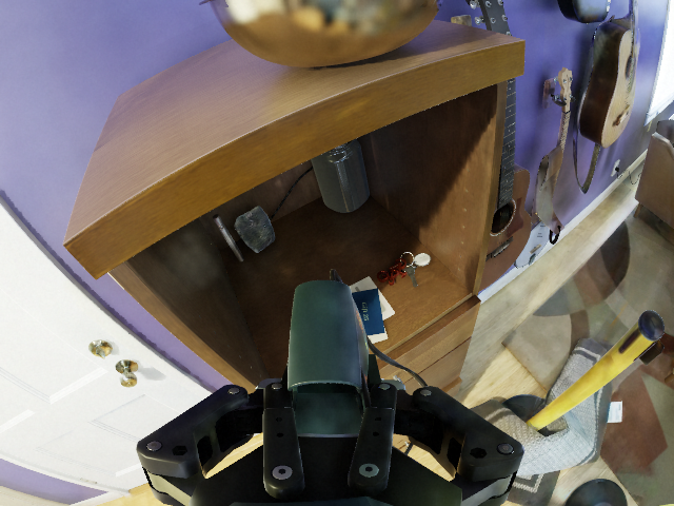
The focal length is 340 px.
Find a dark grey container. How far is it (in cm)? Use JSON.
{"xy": [347, 166], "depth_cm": 59.8}
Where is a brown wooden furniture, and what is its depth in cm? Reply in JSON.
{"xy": [411, 357], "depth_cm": 49.7}
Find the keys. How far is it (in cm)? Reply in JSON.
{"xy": [424, 256], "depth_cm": 56.3}
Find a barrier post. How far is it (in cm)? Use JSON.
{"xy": [631, 350], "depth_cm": 47.9}
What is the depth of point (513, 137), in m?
0.710
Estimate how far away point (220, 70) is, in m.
0.301
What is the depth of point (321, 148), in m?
0.199
